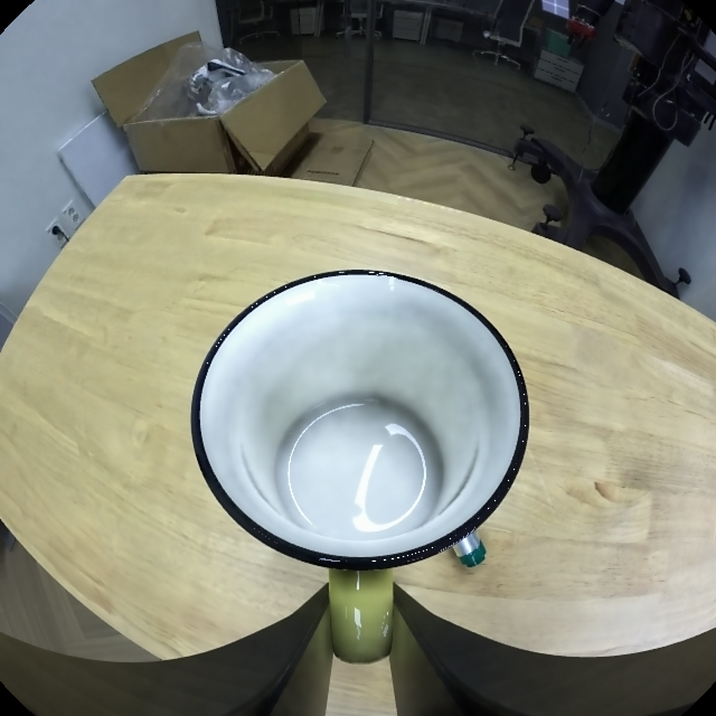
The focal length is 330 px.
If you stretched a string from the mug at column 423, row 405 straight to the spot at pixel column 119, row 139, how long would it be? Answer: Roughly 174.2 cm.
If you stretched a string from the open carton at column 265, row 124 straight to the spot at pixel column 250, row 161, how long would it be? Answer: Roughly 17.3 cm.
If you stretched a string from the spot at pixel column 307, row 425 straight to the spot at pixel column 97, row 267, how long would it be? Answer: Roughly 36.1 cm.
If you stretched a string from the spot at pixel column 44, row 378 straight to the spot at pixel column 342, row 291, how long would it be? Answer: Roughly 36.4 cm.
How far away from the viewer does the open carton at column 265, row 124 sit? Answer: Roughly 103.3 cm.
Please determine whether the mug at column 423, row 405 is closer to the camera than the spot at pixel column 342, row 291. (yes/no) Answer: No.
In this picture, how far from the camera is the spot at pixel column 307, row 425? Answer: Roughly 16.2 cm.
How do the spot at pixel column 44, row 378 and the spot at pixel column 97, row 267 compare, which is closer to the camera? Answer: The spot at pixel column 44, row 378.
